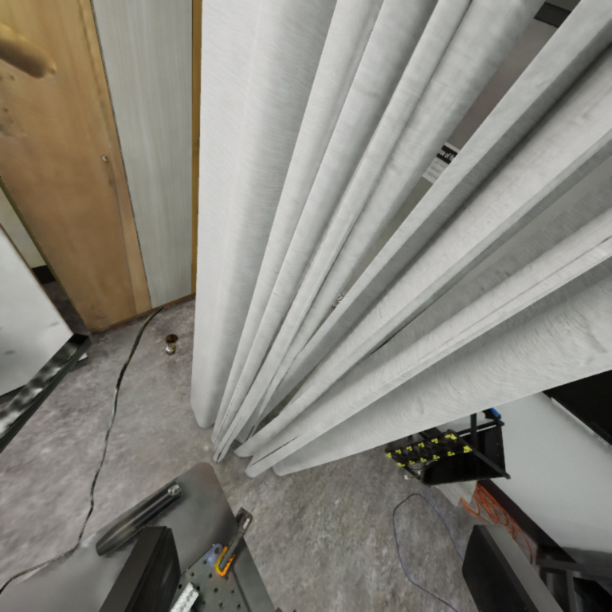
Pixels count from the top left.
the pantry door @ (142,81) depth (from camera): 0.855m.
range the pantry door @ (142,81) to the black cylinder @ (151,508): 1.339m.
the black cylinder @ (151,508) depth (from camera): 0.498m.
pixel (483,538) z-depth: 0.062m.
